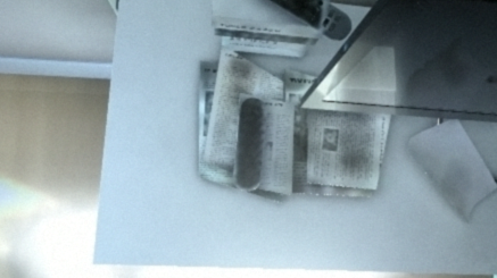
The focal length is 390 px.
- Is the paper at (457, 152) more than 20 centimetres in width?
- nope
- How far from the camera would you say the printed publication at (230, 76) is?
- The camera is 61.0 centimetres from the printed publication at (230, 76).
